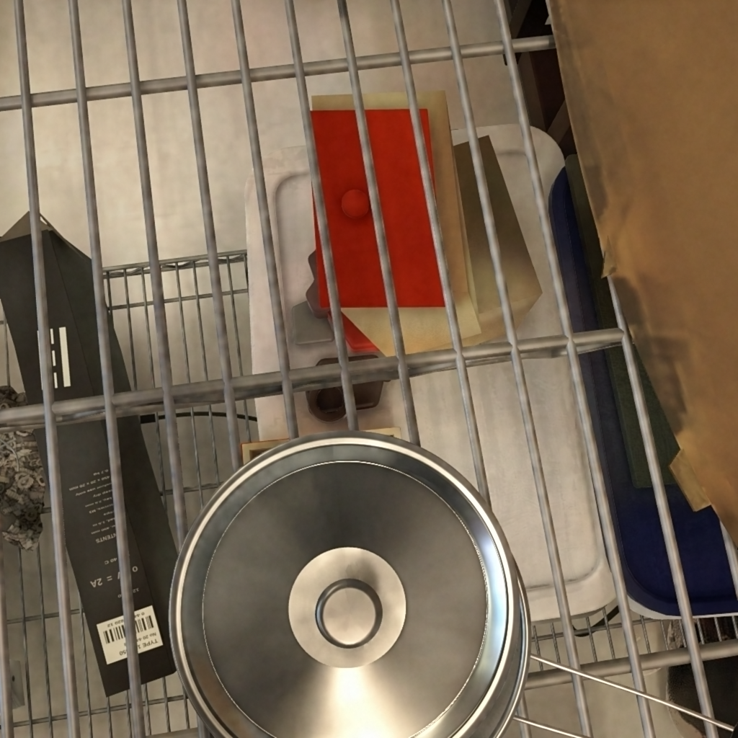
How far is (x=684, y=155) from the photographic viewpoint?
245mm

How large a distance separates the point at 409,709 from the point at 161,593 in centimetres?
56.1

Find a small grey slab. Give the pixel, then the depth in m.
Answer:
[318,329], 0.687 m

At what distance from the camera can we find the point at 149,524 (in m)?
0.748

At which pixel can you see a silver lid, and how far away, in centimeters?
(375, 599), 20.0 centimeters

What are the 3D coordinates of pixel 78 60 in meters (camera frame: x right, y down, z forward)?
(-0.106, -0.113, 0.273)

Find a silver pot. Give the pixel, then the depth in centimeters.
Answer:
[518, 679], 21.1 centimeters

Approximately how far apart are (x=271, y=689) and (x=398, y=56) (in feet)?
0.735

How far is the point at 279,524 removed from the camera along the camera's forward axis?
0.697 ft

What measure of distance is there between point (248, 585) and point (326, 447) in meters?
0.045

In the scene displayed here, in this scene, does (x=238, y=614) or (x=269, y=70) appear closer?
(x=238, y=614)

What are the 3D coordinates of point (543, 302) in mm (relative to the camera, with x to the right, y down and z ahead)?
(166, -63, 706)

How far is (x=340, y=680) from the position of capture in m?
0.207

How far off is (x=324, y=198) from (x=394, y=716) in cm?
36.1

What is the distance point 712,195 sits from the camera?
23.9 centimetres

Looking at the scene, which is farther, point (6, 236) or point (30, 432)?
point (30, 432)

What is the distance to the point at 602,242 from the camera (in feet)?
0.867

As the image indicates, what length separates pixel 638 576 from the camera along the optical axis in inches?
24.72

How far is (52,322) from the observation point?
0.728 meters

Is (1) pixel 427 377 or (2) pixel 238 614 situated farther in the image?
(1) pixel 427 377
